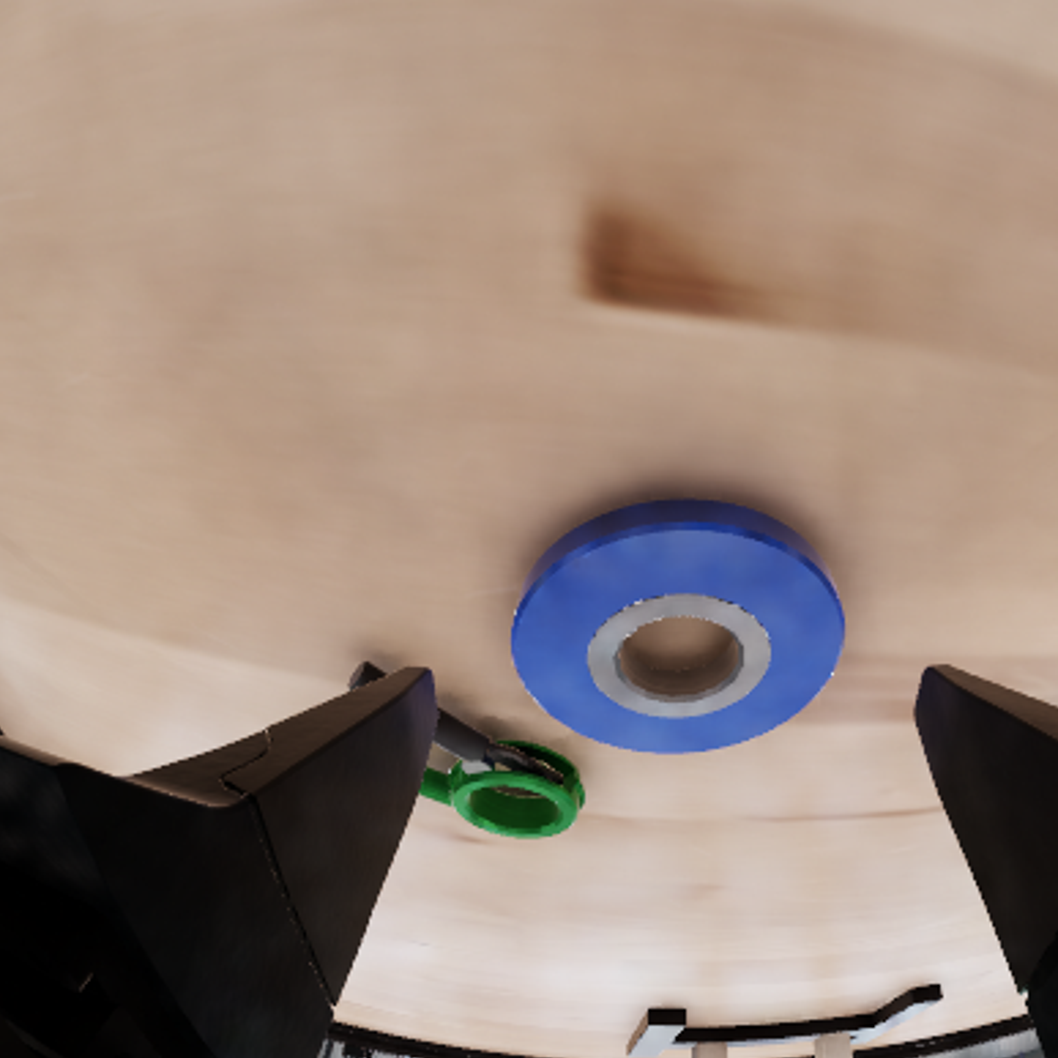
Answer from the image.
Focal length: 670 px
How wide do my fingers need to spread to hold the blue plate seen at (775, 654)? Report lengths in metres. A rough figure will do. approximately 0.06 metres
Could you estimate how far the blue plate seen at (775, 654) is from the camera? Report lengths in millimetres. approximately 121 millimetres
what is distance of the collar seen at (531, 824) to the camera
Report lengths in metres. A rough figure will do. approximately 0.16 metres
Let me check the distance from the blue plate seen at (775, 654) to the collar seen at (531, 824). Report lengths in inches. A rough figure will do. approximately 3 inches
